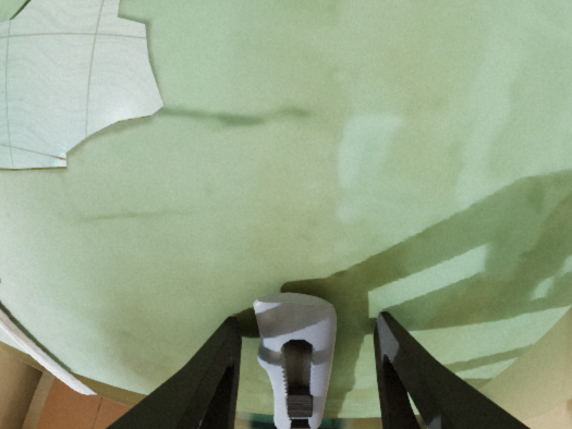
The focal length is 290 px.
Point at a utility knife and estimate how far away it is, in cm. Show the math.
Location: (288, 344)
Endpoints: (261, 366), (332, 361)
Apparent span = √((332 - 261)² + (366 - 361)²) = 71 px
Real span ≈ 2.7 cm
Depth = focal length · real span / apparent span = 290 · 2.7 / 71 = 11.0 cm
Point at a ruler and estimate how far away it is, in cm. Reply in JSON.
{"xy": [56, 369], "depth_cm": 14.7}
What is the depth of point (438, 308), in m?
0.10
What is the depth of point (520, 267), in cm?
8.6
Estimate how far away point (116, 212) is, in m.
0.07
